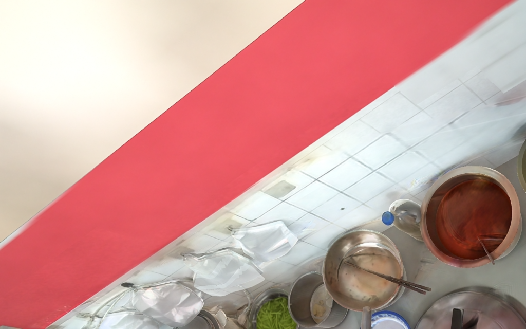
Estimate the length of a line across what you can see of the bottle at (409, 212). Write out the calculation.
True span ≈ 8.4 cm
Edge pixels: (401, 230), (415, 202)
Apparent span = √((415 − 401)² + (230 − 202)²) = 31 px
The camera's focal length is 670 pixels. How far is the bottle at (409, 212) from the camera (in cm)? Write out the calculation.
Distance from the camera = focal length × true span / apparent span = 670 × 8.4 / 31 = 181.5 cm
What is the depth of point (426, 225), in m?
1.747
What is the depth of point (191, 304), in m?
1.970
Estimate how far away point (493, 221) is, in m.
1.671
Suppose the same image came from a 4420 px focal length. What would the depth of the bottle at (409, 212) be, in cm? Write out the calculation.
Distance from the camera = focal length × true span / apparent span = 4420 × 8.4 / 31 = 1197.7 cm
